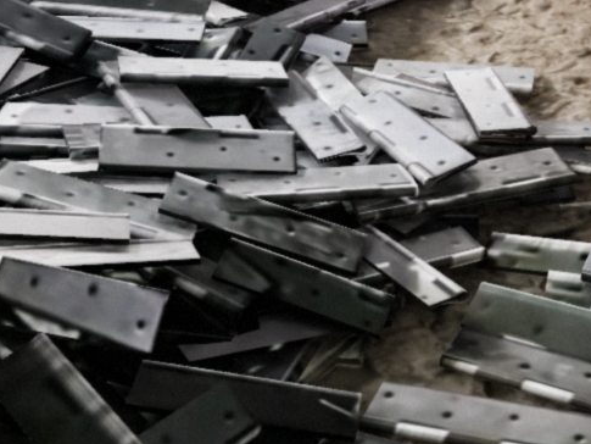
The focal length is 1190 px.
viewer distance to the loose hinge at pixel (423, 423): 62.0 centimeters
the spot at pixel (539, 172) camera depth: 75.6 centimeters
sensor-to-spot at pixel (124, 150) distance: 73.4 centimeters
